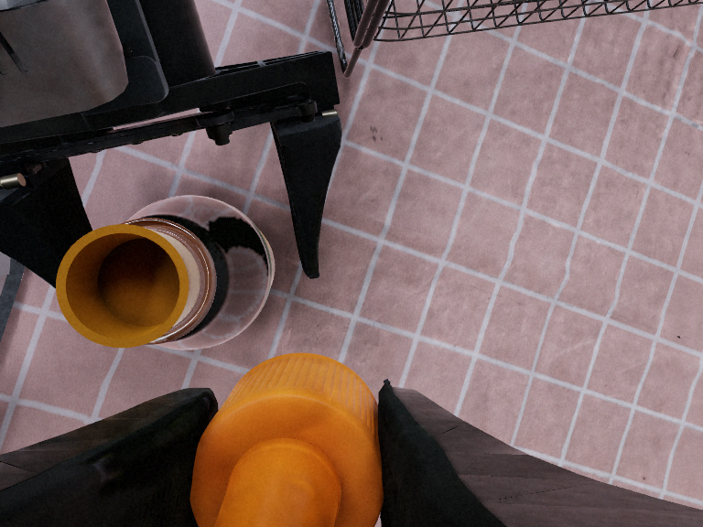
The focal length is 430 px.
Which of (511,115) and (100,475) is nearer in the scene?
(100,475)

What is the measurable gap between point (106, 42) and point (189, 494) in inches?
3.30

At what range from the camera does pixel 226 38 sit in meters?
0.234

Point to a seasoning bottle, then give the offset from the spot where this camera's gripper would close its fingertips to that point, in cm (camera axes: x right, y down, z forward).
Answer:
[208, 243], offset (-2.9, -3.8, 3.5)

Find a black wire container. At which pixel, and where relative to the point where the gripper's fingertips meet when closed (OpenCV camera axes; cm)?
(373,7), offset (1.8, -13.4, 8.8)

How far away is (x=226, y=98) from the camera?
0.147m

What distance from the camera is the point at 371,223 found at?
9.72 inches

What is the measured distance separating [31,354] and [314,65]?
0.205 meters

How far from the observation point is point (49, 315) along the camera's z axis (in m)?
0.223

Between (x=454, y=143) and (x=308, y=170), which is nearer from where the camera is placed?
(x=308, y=170)

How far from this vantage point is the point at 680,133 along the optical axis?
11.04 inches

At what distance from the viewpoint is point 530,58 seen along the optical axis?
26.3 centimetres

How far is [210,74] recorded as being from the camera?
6.02 inches

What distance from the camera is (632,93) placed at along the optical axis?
0.274 m

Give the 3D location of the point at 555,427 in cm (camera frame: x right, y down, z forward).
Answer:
(12.9, 10.4, 27.1)

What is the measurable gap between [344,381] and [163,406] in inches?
1.13

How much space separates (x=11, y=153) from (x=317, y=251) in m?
0.118

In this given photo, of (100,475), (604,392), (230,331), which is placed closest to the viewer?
(100,475)

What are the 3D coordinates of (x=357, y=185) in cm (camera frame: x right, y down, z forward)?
(0.3, -4.5, 24.7)
